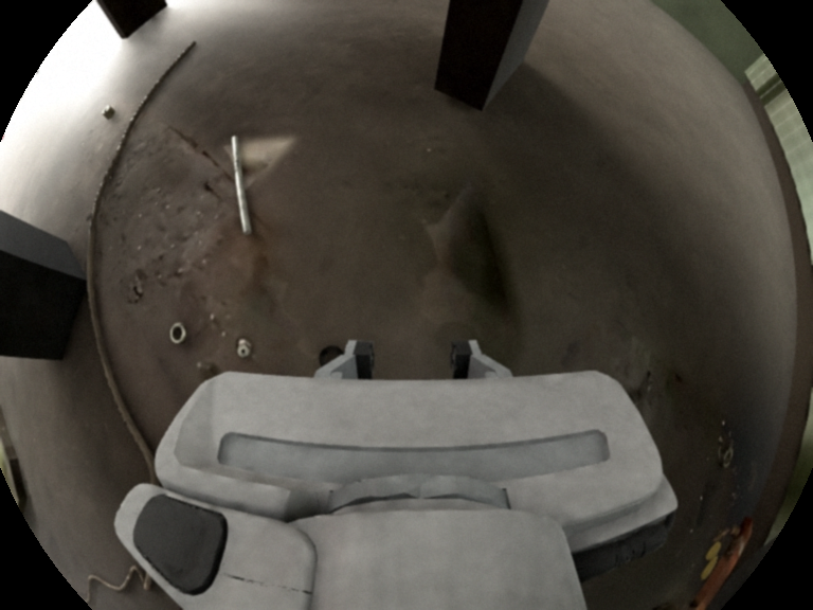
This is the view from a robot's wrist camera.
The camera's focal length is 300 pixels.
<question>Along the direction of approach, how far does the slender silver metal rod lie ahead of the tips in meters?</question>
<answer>0.145m.</answer>
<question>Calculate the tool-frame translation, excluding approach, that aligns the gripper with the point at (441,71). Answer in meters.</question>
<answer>Right 0.040m and up 0.235m.</answer>
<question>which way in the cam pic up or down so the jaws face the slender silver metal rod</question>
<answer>Up.</answer>
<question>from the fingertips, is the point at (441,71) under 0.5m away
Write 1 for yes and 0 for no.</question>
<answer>1</answer>
